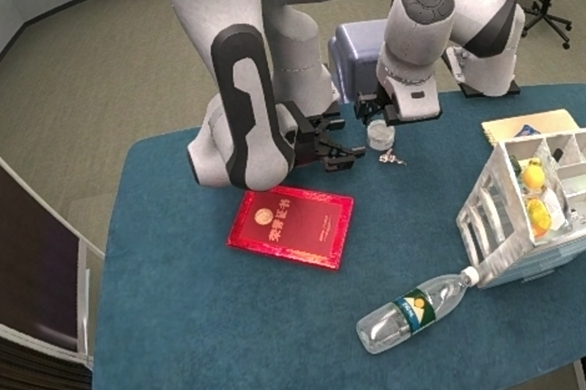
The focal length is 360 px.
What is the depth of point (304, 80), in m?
0.765
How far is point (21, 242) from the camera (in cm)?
90.2
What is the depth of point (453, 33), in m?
0.458
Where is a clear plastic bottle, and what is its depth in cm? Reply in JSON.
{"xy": [430, 299], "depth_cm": 51.8}
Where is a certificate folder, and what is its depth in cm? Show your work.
Location: (298, 227)
Edges: (239, 210), (345, 235)
Size in pixels = √((345 - 239)² + (235 - 210)²) = 109 px
Physical size ≈ 21.5 cm
Distance = focal length · physical size / size in pixels = 360 · 21.5 / 109 = 71.0 cm
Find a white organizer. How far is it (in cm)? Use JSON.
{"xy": [504, 259], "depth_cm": 47.8}
